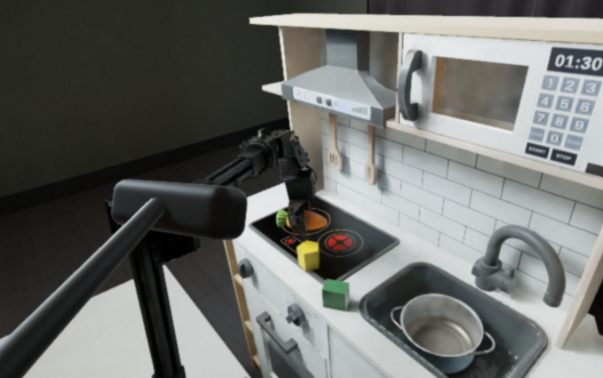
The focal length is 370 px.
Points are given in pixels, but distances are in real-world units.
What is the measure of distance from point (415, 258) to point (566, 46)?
0.43 m

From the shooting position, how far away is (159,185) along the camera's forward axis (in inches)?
8.31

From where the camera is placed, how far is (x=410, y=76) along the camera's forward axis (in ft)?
1.54

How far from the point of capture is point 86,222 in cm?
202.2

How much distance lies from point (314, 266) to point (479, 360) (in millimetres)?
302

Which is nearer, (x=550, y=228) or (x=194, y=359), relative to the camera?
(x=550, y=228)

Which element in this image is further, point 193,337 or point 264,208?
point 264,208

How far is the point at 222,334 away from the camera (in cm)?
126.4

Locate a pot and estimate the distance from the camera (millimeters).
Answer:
[427, 316], 611 millimeters

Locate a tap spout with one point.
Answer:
[557, 269]

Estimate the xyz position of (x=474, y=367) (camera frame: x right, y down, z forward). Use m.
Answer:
(0.260, 0.268, 0.526)

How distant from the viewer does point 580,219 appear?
46.4cm

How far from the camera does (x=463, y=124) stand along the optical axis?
1.489ft

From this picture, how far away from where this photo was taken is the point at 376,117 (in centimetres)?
56.4

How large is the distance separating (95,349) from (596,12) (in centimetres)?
143.5

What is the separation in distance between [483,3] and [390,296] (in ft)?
3.46

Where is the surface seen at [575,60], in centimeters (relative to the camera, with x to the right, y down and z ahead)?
(26.3, -12.2, 33.5)

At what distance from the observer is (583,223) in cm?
46.3

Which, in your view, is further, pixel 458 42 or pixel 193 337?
pixel 193 337
